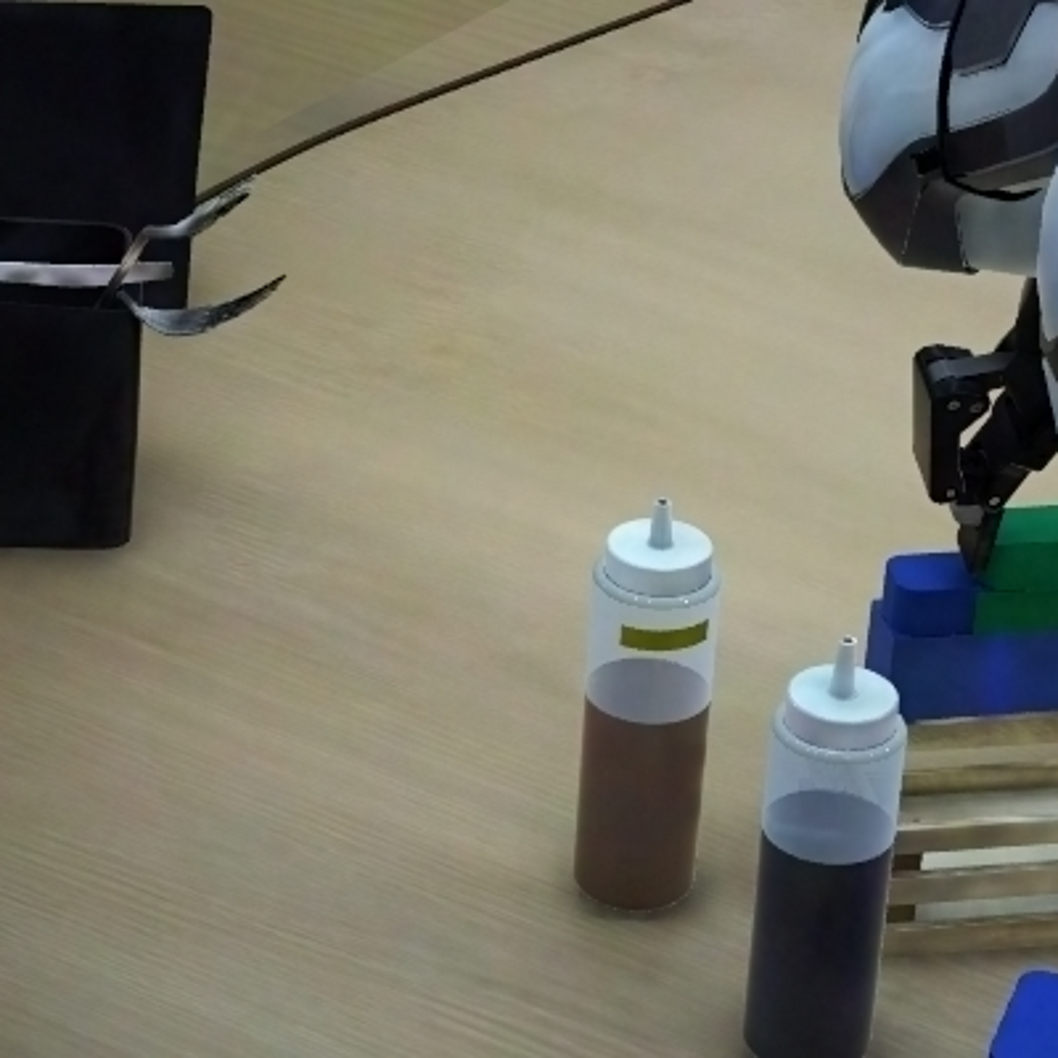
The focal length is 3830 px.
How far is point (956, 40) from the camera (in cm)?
113.0
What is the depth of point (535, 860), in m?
1.517
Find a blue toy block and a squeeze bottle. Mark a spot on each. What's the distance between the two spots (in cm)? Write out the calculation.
Blue toy block: at (905, 646), depth ≈ 147.2 cm
Squeeze bottle: at (818, 950), depth ≈ 137.7 cm
Offset across the image ≈ 11.2 cm
Depth offset = 147.2 − 137.7 = 9.5 cm
Distance = √(offset across the image² + depth offset²) = √(11.2² + 9.5²) = 14.7 cm
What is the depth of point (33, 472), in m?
1.682
